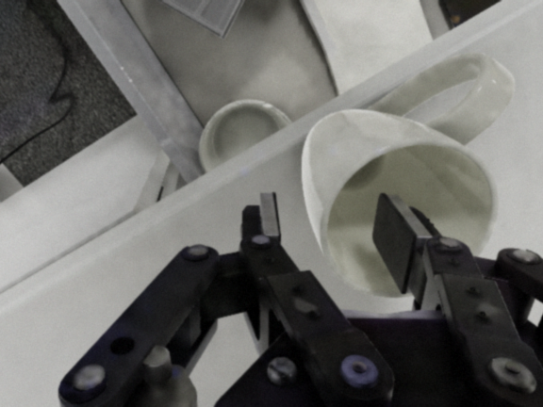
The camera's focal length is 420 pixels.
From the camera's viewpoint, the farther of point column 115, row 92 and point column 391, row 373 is point column 115, row 92.
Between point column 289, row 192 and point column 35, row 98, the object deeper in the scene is point column 35, row 98.
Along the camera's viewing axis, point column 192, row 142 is 41.7 cm out.
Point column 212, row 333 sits 12.3 cm from the camera.
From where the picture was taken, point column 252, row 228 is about 14.3 cm away.
